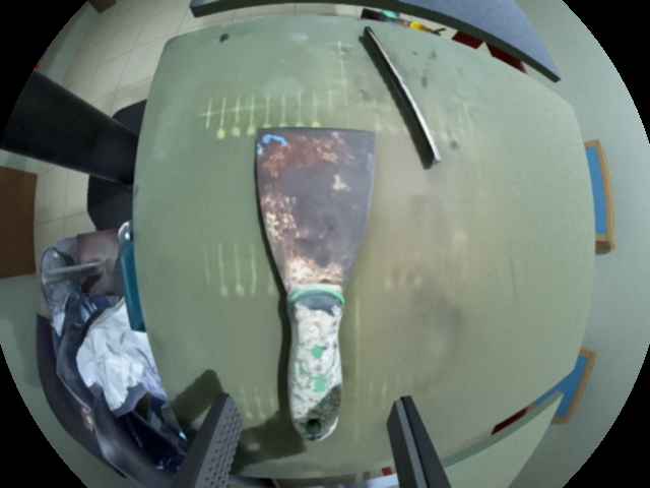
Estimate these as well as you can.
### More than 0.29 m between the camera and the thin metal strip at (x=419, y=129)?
Nope

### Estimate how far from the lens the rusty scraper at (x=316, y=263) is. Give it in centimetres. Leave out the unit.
12.4

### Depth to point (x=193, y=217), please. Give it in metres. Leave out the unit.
0.125

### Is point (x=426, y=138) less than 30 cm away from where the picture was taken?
Yep

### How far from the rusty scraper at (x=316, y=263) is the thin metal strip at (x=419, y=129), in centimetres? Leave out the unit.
10.7

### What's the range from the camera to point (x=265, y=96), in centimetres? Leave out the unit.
12.6

